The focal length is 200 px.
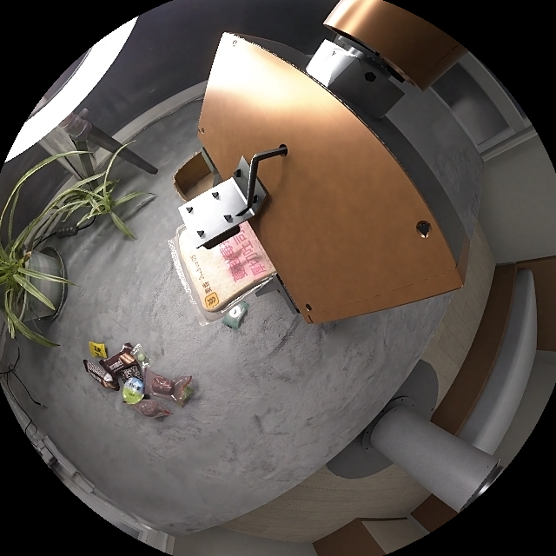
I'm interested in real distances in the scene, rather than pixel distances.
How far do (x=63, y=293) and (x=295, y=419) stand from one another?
1.705ft

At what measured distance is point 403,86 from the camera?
1.758 ft

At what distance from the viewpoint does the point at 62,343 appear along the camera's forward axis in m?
0.242

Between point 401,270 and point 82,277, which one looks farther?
point 82,277

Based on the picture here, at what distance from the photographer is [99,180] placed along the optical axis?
0.283 meters

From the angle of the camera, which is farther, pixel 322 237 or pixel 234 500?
pixel 234 500

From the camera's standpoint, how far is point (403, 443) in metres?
0.363

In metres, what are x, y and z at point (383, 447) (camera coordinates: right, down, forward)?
(0.325, 0.523, 0.416)

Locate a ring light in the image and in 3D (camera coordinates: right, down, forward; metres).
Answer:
(104,142), at (-0.252, -0.196, 0.173)

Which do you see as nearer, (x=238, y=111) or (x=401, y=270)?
(x=401, y=270)

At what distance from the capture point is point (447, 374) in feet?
3.372

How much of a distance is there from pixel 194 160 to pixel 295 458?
0.604 metres

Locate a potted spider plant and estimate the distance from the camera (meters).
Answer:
(50,274), 0.212 meters

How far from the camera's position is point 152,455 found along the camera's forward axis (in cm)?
26.0

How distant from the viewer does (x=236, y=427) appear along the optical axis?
30.6 centimetres

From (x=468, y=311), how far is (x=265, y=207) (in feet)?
6.105

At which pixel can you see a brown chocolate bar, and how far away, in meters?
(113, 369), 0.253 meters

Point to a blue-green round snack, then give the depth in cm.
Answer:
(131, 387), 25.3 cm

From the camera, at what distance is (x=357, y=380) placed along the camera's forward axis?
359 millimetres

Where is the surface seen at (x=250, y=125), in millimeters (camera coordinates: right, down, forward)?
(-12, -69, 74)

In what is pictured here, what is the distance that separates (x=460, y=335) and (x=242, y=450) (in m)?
1.644
